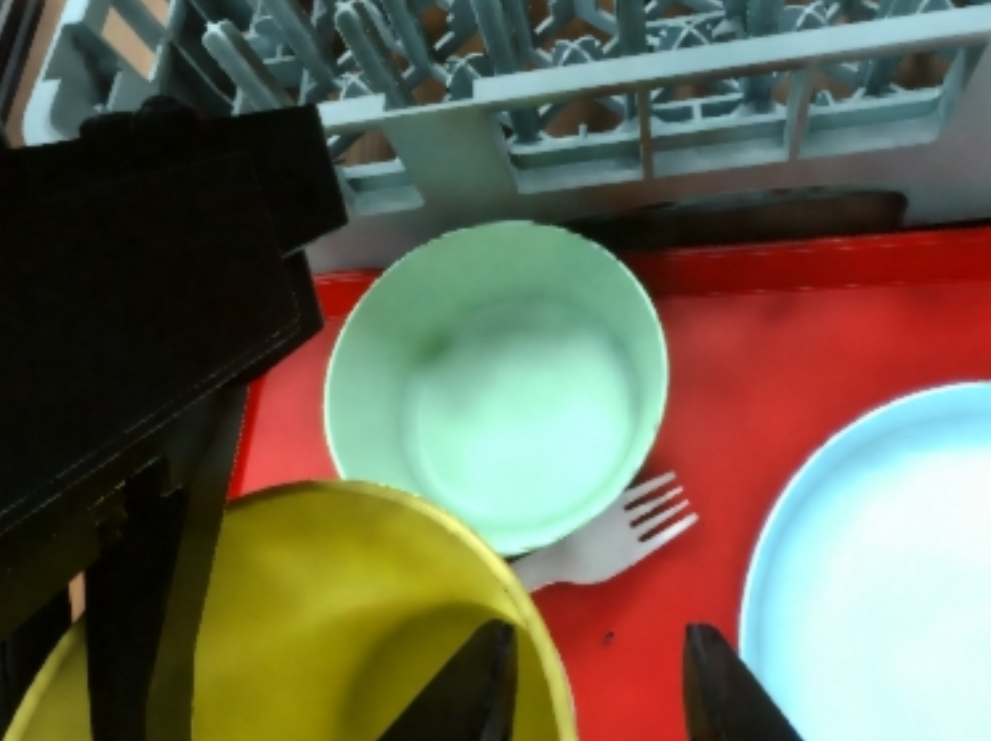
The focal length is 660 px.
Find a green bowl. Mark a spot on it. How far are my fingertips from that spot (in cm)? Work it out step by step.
Where the fingertips would meet: at (599, 664), depth ≈ 9.1 cm
Green bowl: at (543, 373), depth ≈ 27.1 cm
Forward = object depth − fingertip depth = 27.1 − 9.1 = 18.0 cm
Right of the fingertips ≈ -1.7 cm
Down from the fingertips ≈ -2.4 cm
Total distance = √(forward² + right² + down²) = √(18.0² + (-1.7)² + (-2.4)²) = 18.2 cm
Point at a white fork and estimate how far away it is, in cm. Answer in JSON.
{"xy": [572, 559], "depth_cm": 23.9}
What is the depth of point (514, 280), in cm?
27.3
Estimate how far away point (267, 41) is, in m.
0.354
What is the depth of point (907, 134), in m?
0.237
